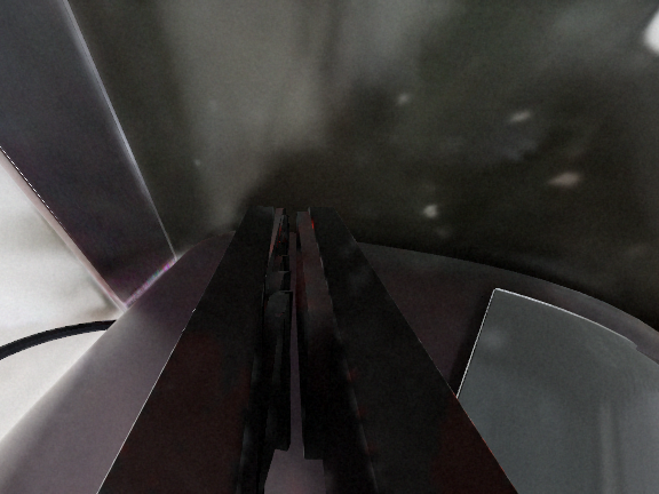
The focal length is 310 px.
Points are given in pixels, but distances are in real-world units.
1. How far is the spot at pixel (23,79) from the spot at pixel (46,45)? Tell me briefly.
Approximately 0.022 m.
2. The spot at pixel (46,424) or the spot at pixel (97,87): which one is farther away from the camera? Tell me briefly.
That would be the spot at pixel (97,87).
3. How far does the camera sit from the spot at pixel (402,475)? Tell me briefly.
About 0.021 m from the camera.
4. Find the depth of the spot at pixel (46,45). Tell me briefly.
Somewhere near 0.142 m.
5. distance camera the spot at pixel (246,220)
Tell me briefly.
I'd say 0.067 m.
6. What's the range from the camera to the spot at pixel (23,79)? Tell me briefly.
It's roughly 0.137 m from the lens.
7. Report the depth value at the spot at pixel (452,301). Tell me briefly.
0.120 m, roughly.
